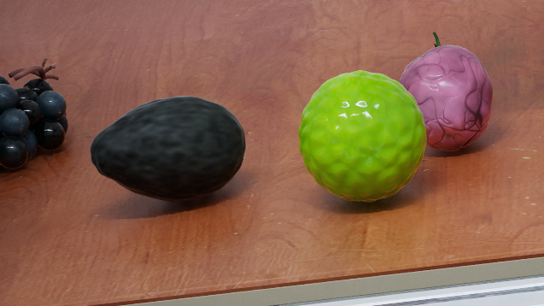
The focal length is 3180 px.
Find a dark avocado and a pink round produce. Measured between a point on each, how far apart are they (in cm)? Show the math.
Dark avocado: at (162, 150), depth ≈ 175.7 cm
Pink round produce: at (449, 123), depth ≈ 179.4 cm
Difference in the image plane ≈ 15.9 cm
Depth difference = 179.4 − 175.7 = 3.7 cm
Straight-line distance = √(difference in the image plane² + depth difference²) = √(15.9² + 3.7²) = 16.3 cm
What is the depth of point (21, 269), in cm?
172.3
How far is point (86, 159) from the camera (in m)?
1.900
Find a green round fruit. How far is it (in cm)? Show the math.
Location: (364, 141)
Edges: (330, 193), (394, 79)
Apparent size = √((394 − 330)² + (193 − 79)²) = 131 px
Actual size ≈ 7.1 cm
Depth = focal length × actual size ÷ apparent size = 3180 × 7.1 ÷ 131 = 172.4 cm
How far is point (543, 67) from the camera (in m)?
1.953
